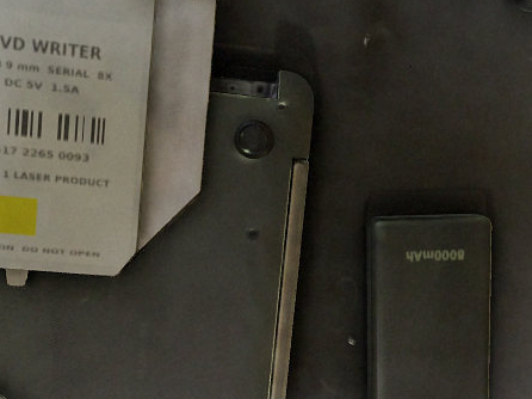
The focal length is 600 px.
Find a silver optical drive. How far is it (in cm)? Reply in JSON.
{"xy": [82, 94], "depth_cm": 25.0}
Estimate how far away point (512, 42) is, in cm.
30.6
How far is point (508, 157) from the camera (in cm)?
31.2
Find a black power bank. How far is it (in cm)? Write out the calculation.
Position in the image: (435, 288)
Endpoints: (367, 376), (489, 376)
Size in pixels = 489 - 367 = 122 px
True size: about 6.3 cm
Distance = focal length * true size / size in pixels = 600 * 6.3 / 122 = 31.0 cm
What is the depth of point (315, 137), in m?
0.299
